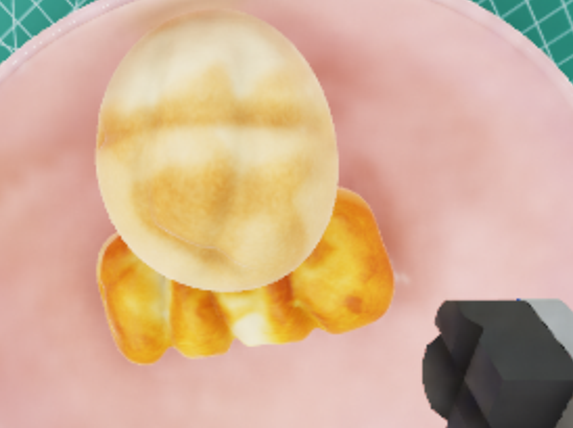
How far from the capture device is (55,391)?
0.206 m

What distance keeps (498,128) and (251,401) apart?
0.151 m

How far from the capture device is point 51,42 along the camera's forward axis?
120 mm

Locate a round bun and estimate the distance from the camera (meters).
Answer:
(205, 186), 0.143 meters

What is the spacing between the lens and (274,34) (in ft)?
0.513

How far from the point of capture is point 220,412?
24.6 cm

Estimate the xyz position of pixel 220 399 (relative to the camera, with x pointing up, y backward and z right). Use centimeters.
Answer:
(-8.6, -24.9, -3.2)

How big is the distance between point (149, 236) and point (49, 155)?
2.43 inches

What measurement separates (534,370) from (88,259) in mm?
198

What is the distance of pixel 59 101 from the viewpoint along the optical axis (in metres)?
0.173

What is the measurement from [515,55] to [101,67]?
11.4 centimetres

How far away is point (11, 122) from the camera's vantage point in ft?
0.507

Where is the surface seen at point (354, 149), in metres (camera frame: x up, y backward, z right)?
(0.025, -0.238, 0.024)

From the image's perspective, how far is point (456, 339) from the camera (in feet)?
0.253

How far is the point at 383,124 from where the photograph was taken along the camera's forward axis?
0.224 m
